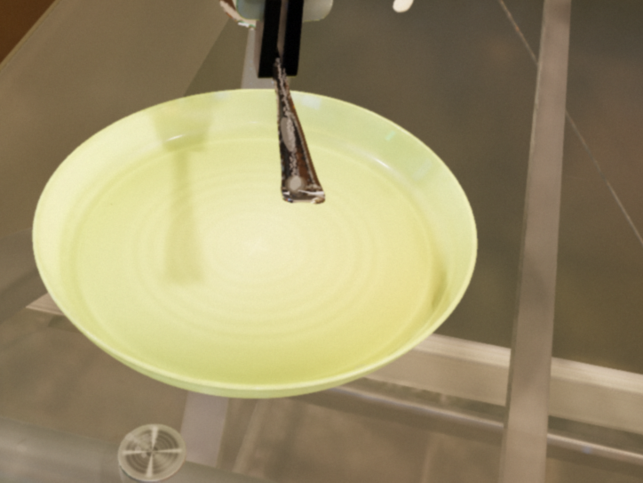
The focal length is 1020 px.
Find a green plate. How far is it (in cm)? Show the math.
Pixel: (254, 273)
Endpoints: (33, 243), (476, 243)
Size in pixels = 476 - 33 = 443 px
Real size: about 18.7 cm
Distance = focal length * real size / size in pixels = 1020 * 18.7 / 443 = 43.1 cm
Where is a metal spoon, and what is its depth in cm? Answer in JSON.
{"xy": [296, 154], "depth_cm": 38.0}
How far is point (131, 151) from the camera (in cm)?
48.4
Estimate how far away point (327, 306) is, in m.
0.419
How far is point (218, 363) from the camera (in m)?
0.394
